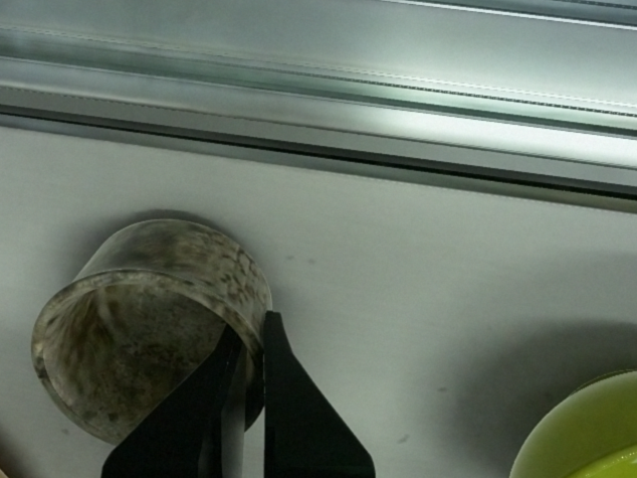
Which is closer to where the photo was taken from, the point at [291, 383] or the point at [5, 14]?
[A] the point at [291, 383]
[B] the point at [5, 14]
[A] the point at [291, 383]

So how far is the point at [5, 14] from the point at [249, 225]?
[A] 215 millimeters
[B] 100 millimeters
[B] 100 millimeters

At what distance from the camera does the point at [249, 225] appear?
[A] 140 millimeters
[B] 205 millimeters
[B] 205 millimeters

Estimate how far from the lens the point at [561, 103] is.
[A] 120 millimeters
[B] 185 millimeters
[C] 286 millimeters
[B] 185 millimeters

Tell me whether the point at [2, 310] is closer to the camera than the point at [562, 248].
[A] No
[B] Yes
[A] No

